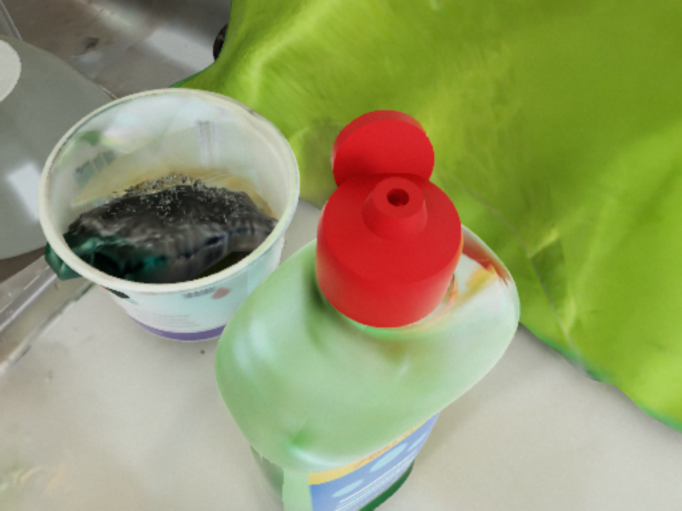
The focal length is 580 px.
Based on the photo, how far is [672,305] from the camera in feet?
0.909

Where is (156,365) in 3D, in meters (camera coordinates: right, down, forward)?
(-0.097, 0.058, 0.307)

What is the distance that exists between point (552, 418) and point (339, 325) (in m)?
0.225

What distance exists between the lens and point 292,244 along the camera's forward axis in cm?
35.1

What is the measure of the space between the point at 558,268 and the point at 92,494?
25.2 centimetres

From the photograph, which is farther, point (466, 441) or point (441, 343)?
point (466, 441)

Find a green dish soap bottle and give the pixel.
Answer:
(327, 377)

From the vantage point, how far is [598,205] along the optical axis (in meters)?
0.277

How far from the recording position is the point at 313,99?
33.2 centimetres

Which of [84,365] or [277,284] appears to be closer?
[277,284]

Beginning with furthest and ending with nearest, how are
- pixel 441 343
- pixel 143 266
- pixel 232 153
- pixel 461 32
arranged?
1. pixel 232 153
2. pixel 461 32
3. pixel 143 266
4. pixel 441 343

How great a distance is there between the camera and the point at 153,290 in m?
0.238

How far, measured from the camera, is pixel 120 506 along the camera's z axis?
271 millimetres

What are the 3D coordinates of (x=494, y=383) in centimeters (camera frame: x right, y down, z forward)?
(8.2, 6.9, 31.1)

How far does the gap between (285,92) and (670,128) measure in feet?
0.642

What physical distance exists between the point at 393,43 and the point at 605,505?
0.257 meters

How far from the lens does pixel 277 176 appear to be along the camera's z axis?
0.977 ft

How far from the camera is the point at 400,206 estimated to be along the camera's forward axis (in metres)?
0.101

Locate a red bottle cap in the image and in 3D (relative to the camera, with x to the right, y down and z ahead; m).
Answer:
(361, 244), at (0.004, -0.002, 0.104)
